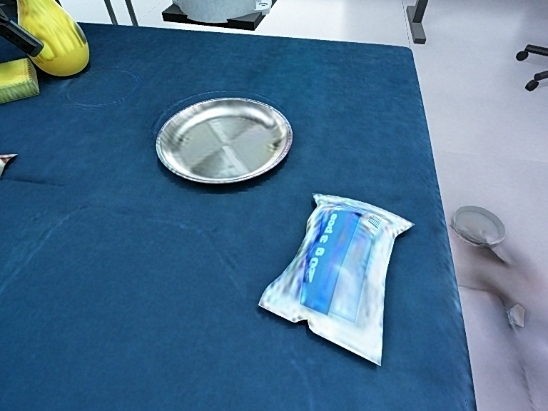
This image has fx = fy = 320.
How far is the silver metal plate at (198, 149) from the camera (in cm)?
33.2
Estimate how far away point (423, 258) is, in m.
0.259
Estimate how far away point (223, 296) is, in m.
0.239
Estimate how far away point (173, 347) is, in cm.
21.6
